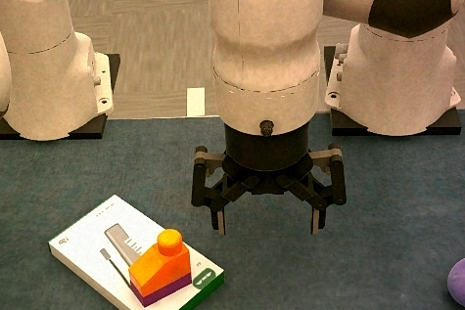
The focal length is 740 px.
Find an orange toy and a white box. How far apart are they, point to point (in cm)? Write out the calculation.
Orange toy: at (156, 271), depth ≈ 79.9 cm
White box: at (112, 224), depth ≈ 92.4 cm
Difference in the image plane ≈ 7.1 cm
Depth difference = 92.4 − 79.9 = 12.5 cm
Straight-line distance = √(difference in the image plane² + depth difference²) = √(7.1² + 12.5²) = 14.4 cm
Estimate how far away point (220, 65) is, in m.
0.59
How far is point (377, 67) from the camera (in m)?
0.96
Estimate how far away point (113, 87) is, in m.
1.16
